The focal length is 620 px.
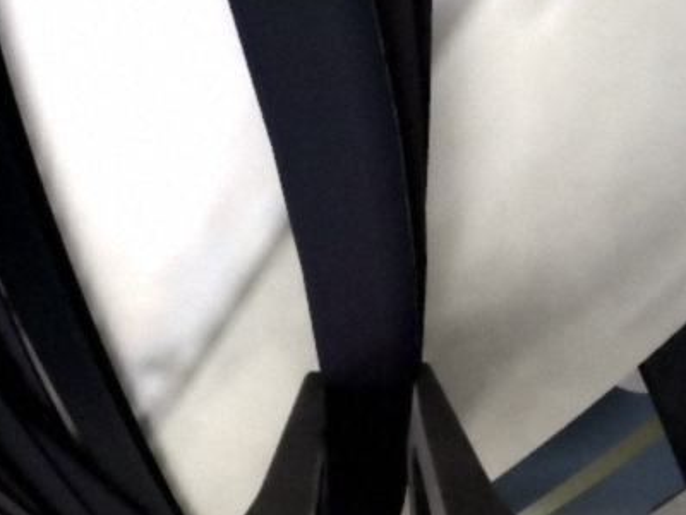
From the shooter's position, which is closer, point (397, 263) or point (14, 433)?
point (397, 263)

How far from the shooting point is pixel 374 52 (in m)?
0.073

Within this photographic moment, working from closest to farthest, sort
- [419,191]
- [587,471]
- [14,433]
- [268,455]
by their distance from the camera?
[419,191] < [14,433] < [268,455] < [587,471]

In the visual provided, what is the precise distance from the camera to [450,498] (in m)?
0.080

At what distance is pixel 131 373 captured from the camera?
152mm

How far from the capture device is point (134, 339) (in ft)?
0.472

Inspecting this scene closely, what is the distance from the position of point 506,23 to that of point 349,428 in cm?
8.0

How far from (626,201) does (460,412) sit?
73 mm

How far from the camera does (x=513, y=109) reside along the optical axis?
0.353 feet

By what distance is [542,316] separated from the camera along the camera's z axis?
0.140 m

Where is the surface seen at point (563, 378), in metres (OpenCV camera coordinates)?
(0.058, 0.032, 0.154)

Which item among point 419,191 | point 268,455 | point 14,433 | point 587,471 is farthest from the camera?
point 587,471

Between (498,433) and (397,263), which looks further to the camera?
(498,433)

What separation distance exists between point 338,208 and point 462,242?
46 mm

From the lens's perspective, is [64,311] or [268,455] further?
[268,455]

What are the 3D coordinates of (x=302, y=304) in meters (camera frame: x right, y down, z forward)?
(-0.009, 0.010, 0.137)

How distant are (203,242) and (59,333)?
0.140 ft

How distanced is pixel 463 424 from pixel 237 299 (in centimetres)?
7.4

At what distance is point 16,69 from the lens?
10.1 centimetres

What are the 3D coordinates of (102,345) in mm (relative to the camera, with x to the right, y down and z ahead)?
(-58, 22, 142)

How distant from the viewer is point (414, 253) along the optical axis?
0.095 m

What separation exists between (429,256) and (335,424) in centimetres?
3.9

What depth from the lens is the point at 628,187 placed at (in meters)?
0.118
